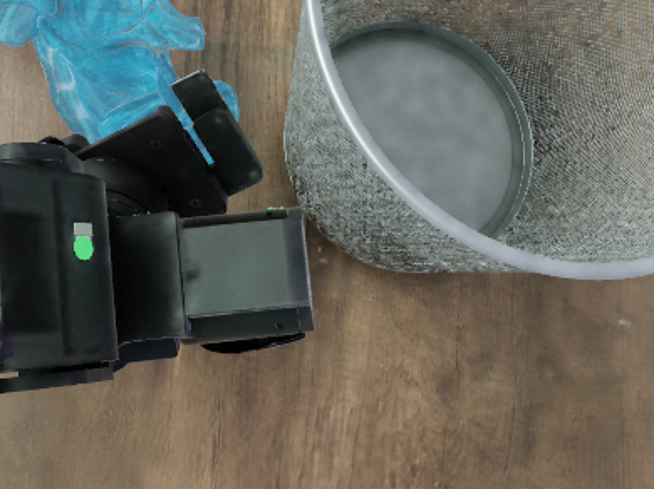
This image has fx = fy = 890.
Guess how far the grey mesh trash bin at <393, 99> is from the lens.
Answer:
The depth is 62.6cm.
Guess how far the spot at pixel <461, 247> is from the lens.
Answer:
The depth is 37.2cm.
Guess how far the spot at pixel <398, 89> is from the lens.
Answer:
The depth is 62.7cm.
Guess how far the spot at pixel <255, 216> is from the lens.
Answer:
The depth is 38.6cm.
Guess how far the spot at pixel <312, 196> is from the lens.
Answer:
The depth is 53.7cm.
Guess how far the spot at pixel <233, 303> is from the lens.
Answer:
The depth is 35.5cm.
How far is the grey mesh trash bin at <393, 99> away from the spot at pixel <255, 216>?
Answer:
26.8cm
